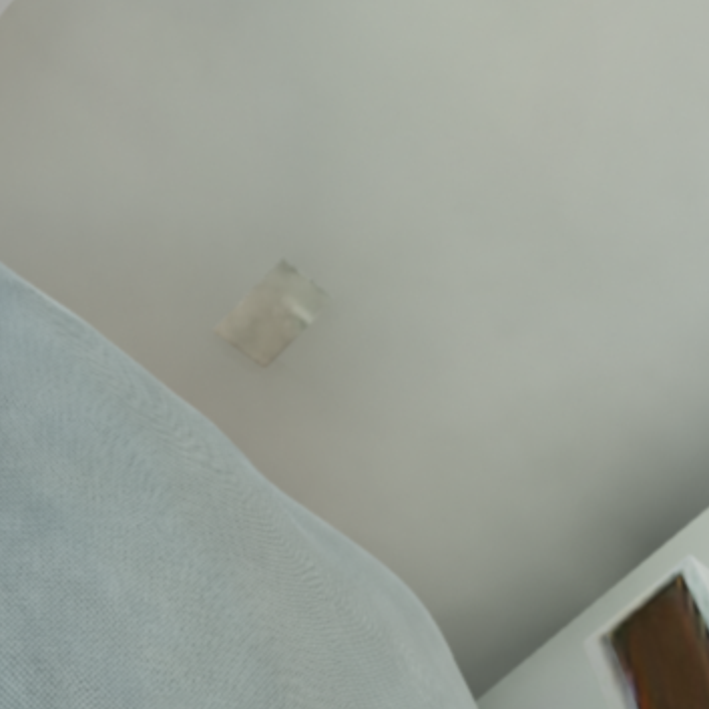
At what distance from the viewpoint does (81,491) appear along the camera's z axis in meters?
0.50

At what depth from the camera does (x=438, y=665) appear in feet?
2.04

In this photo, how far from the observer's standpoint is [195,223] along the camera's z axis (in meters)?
1.80

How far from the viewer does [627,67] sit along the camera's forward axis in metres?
1.78

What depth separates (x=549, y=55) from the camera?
176.4 centimetres

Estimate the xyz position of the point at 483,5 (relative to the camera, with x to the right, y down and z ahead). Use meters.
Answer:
(0.138, -0.375, 1.722)

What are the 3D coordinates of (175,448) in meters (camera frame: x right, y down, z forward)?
(-0.062, 0.033, 0.545)

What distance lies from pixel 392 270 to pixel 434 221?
3.02 inches

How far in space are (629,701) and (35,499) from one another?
1.22 m

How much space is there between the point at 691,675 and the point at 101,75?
87.2 cm

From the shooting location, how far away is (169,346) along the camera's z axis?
6.173ft

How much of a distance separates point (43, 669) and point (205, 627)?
60mm

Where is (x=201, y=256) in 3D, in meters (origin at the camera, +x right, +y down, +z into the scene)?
(-0.176, -0.113, 1.826)

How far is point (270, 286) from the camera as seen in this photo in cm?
185.2

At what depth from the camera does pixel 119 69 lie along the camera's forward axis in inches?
66.77

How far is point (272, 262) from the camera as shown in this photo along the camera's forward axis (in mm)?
1844

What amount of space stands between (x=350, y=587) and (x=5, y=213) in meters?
1.26
